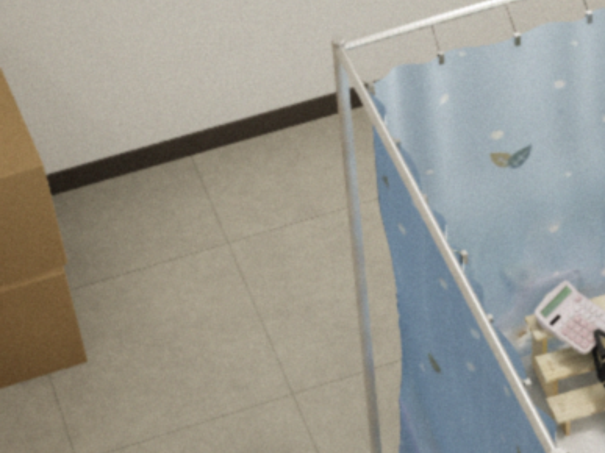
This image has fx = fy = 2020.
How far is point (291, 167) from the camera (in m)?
6.03
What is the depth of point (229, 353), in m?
5.55
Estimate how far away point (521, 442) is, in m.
3.47
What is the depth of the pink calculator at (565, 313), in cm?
433.8
